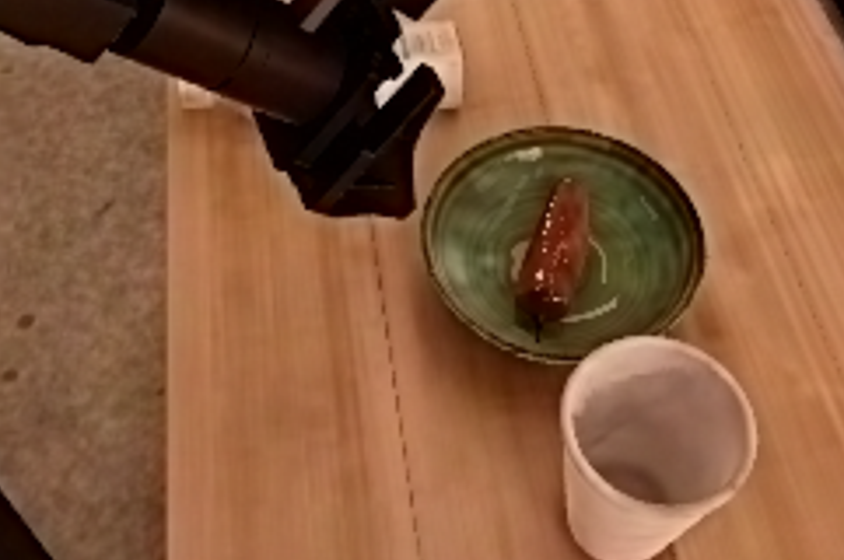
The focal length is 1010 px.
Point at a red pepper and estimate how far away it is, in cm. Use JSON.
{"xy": [569, 225], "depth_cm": 71.4}
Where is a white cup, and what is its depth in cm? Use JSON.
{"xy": [642, 456], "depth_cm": 63.2}
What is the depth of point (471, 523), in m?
0.617
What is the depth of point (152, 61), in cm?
46.3
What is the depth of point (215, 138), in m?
0.783
